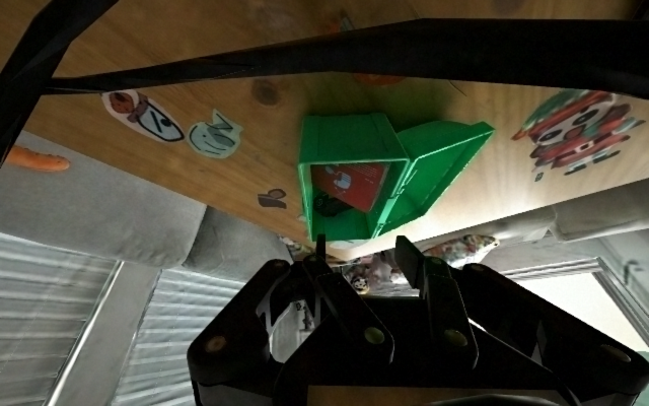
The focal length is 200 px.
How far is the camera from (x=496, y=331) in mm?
95

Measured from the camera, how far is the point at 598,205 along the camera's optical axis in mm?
1071

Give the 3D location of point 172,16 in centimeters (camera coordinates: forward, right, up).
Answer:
(11.8, -8.9, 10.9)

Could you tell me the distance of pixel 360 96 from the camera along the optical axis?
6.46 inches

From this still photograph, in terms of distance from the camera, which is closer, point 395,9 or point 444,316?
point 444,316

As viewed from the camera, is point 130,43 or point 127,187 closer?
point 130,43

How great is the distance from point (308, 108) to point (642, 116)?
31.8 centimetres

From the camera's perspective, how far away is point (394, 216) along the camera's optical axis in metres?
0.263

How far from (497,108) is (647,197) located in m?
1.669

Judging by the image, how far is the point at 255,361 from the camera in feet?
0.202

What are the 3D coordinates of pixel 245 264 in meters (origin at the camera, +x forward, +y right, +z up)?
(1.237, -0.479, -0.374)

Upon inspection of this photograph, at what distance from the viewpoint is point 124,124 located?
0.569ft

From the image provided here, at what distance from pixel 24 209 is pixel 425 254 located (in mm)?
1686

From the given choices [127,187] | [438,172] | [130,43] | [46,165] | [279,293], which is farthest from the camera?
[127,187]

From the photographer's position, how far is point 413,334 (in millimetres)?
70

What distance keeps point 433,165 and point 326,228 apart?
0.468 ft

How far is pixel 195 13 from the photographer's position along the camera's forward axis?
118 mm
